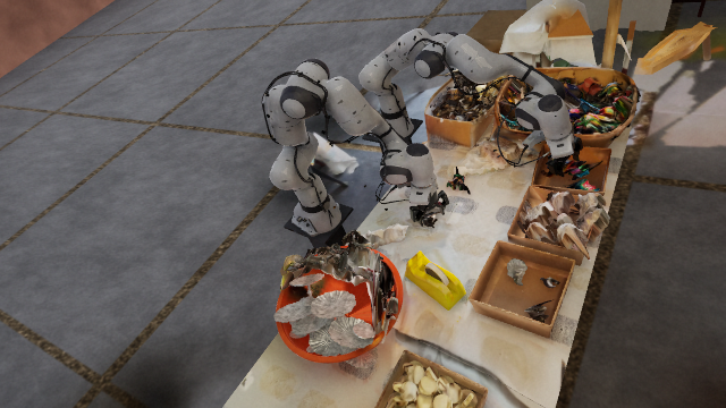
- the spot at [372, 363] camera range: 1.2 m
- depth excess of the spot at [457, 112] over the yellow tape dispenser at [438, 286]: 0.6 m
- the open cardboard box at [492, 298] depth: 1.3 m
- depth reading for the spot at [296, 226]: 1.8 m
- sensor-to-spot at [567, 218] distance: 1.3 m
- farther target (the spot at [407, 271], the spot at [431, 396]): the spot at [407, 271]
